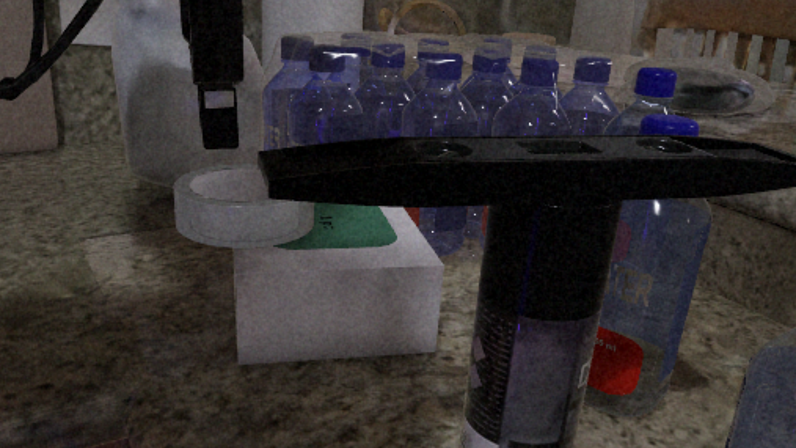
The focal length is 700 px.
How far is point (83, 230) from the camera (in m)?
0.654
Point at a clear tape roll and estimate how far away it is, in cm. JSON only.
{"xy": [255, 220], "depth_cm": 46.1}
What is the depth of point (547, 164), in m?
0.250
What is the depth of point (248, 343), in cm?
45.1
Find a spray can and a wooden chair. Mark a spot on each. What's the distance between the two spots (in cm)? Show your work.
Spray can: pixel (531, 356), depth ≈ 27.9 cm
Wooden chair: pixel (726, 13), depth ≈ 103.7 cm
Offset in the image plane ≈ 59.9 cm
Depth offset = 103.7 - 27.9 = 75.8 cm
Straight-line distance = √(offset in the image plane² + depth offset²) = √(59.9² + 75.8²) = 96.6 cm
